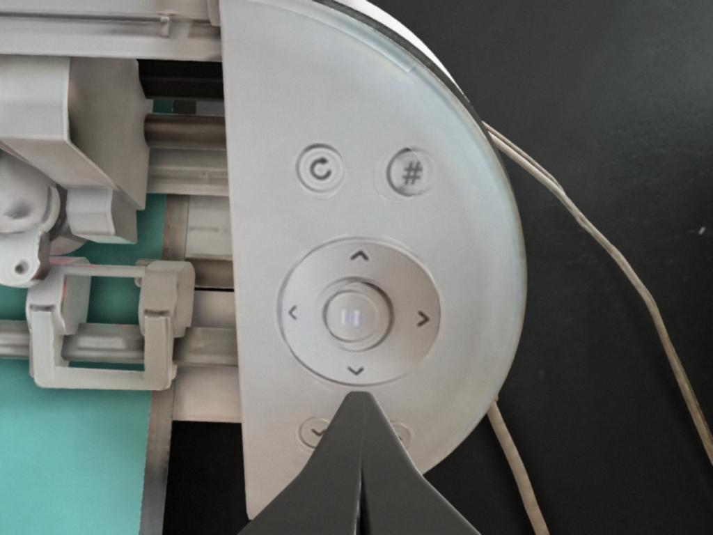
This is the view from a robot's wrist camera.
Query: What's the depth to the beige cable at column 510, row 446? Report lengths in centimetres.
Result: That's 21.3 cm.
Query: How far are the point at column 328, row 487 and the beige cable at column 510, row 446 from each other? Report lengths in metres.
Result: Around 0.154 m, point to point.
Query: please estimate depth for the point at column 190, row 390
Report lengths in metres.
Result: 0.196 m.
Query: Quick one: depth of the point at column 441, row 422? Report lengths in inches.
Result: It's about 6.3 in away.
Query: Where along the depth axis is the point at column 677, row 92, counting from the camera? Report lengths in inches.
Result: Somewhere near 9.6 in.
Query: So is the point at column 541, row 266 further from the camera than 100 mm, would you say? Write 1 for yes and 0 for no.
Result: 1
